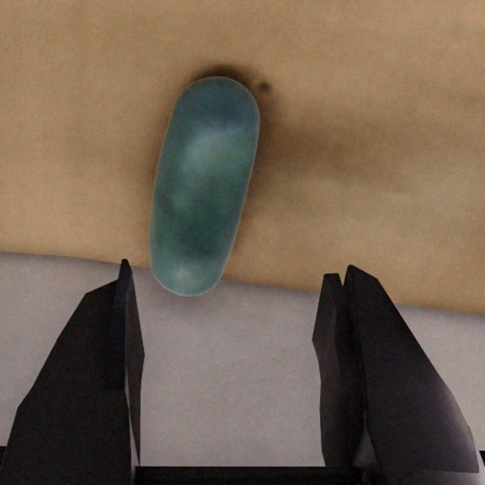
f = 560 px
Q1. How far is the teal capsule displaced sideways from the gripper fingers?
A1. Left 7 millimetres.

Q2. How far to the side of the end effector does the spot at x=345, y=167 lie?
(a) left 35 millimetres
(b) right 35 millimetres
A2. b

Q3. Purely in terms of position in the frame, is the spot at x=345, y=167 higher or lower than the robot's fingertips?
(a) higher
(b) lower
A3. a

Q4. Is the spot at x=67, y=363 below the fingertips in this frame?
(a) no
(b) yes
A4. b

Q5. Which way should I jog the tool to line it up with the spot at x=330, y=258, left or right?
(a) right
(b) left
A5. a

